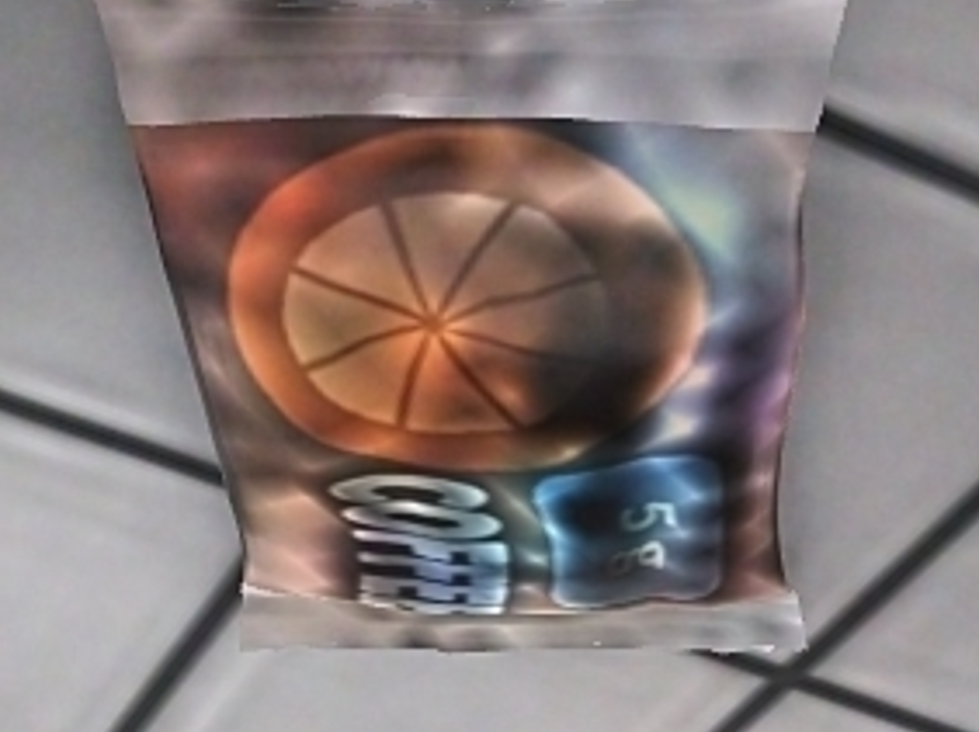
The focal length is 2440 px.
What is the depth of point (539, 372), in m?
0.140
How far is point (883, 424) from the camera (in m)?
0.156
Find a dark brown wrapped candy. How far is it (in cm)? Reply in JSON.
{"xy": [494, 254], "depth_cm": 13.6}
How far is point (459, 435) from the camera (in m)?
0.144
